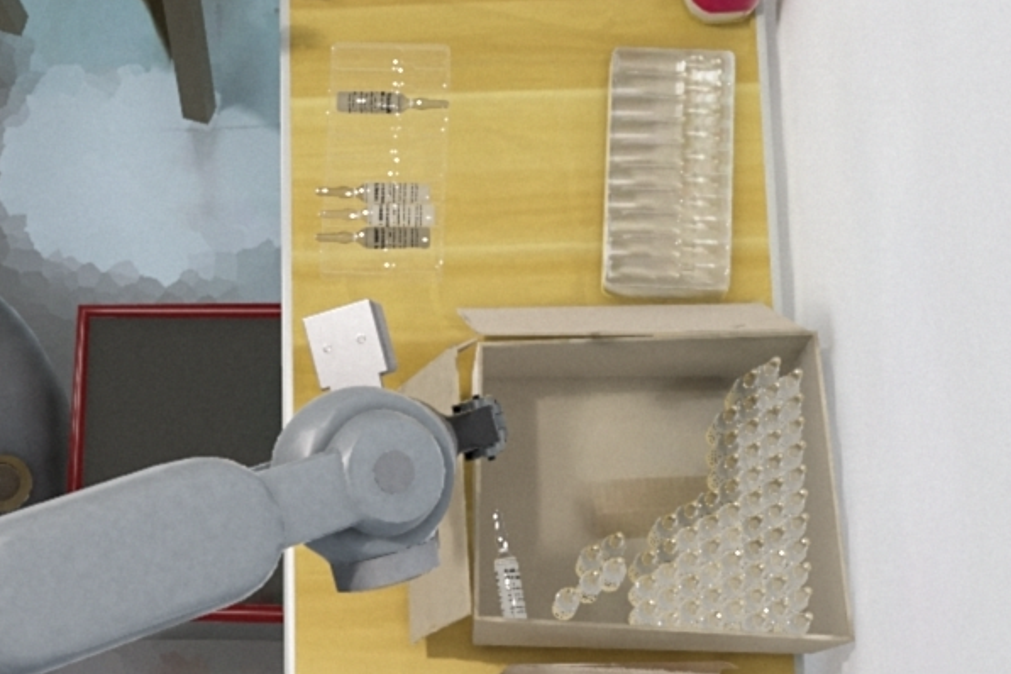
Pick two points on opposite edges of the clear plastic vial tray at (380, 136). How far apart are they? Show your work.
Physical size ≈ 10.0 cm
Opposite edges: (325, 160), (446, 165)
Size in pixels = √((446 − 325)² + (165 − 160)²) = 121 px
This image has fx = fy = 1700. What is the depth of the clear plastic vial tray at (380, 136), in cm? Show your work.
Depth = focal length × physical size ÷ size in pixels = 1700 × 10.0 ÷ 121 = 140.5 cm
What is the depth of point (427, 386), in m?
1.290
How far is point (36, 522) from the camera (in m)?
0.785
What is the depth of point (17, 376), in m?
1.898
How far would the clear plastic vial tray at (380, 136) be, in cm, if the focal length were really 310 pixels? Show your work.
Depth = focal length × physical size ÷ size in pixels = 310 × 10.0 ÷ 121 = 25.6 cm
